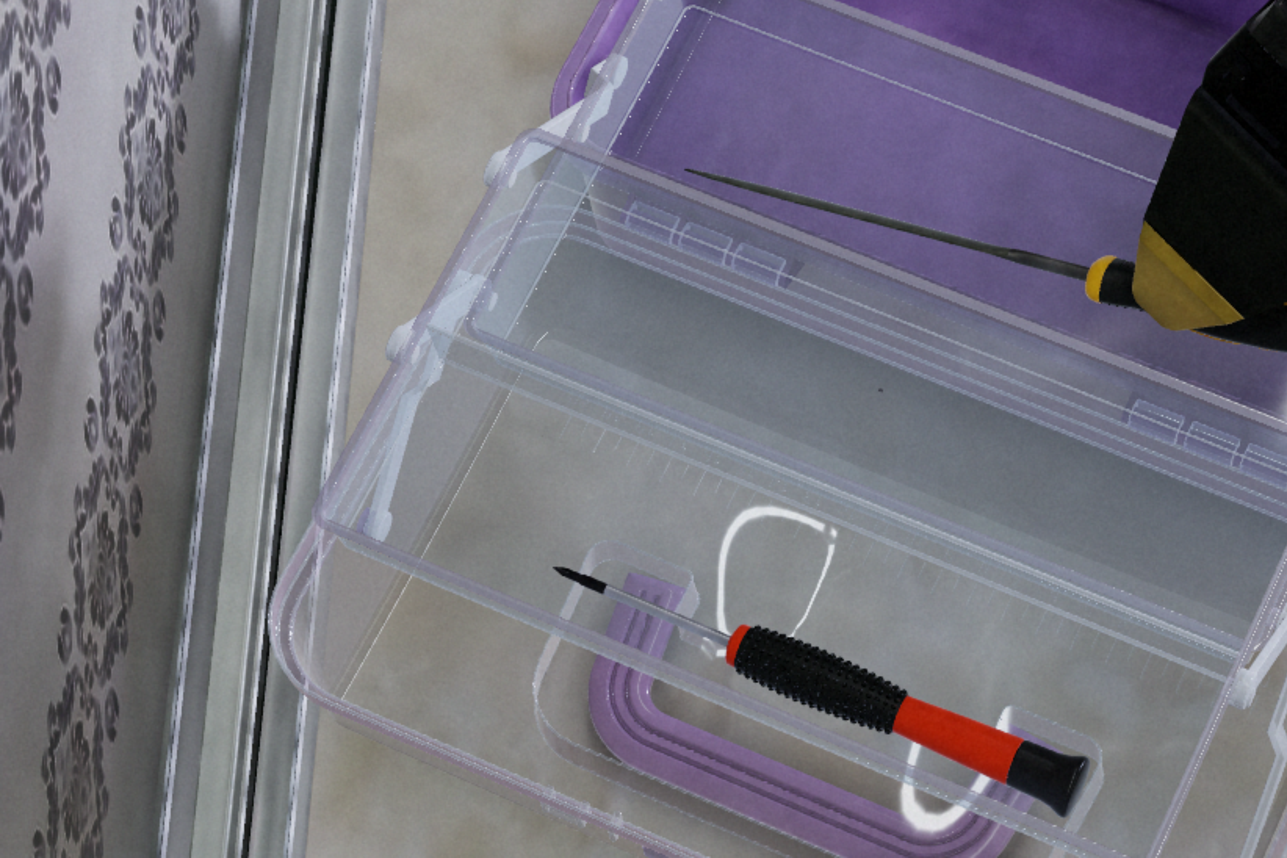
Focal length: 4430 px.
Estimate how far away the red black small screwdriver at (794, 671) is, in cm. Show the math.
Physical size: about 14.2 cm
Endpoints: (565, 577), (1081, 790)
Apparent size = sqrt((1081 - 565)^2 + (790 - 577)^2) = 558 px
Depth = focal length * physical size / apparent size = 4430 * 14.2 / 558 = 112.7 cm
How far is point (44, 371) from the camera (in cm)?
112.0
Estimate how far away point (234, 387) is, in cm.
130.8
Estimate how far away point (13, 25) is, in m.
1.088
